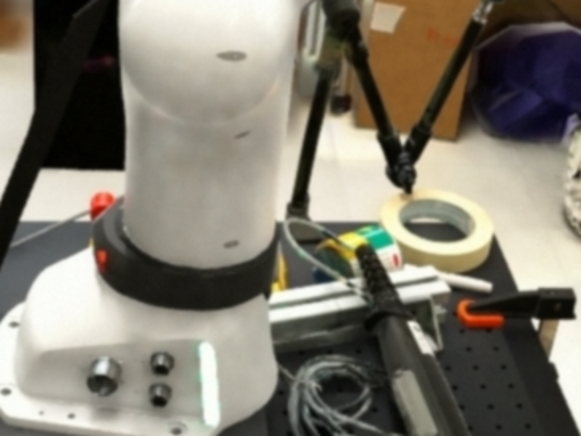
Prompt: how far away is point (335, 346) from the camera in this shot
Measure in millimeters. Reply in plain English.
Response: Looks like 1199 millimetres.

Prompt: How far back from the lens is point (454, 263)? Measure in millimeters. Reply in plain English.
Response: 1320 millimetres.

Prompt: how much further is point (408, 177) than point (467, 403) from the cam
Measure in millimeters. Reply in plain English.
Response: 216 millimetres, approximately.

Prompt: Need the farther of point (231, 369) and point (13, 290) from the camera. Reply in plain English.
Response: It's point (13, 290).

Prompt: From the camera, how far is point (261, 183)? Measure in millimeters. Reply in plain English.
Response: The depth is 925 millimetres.

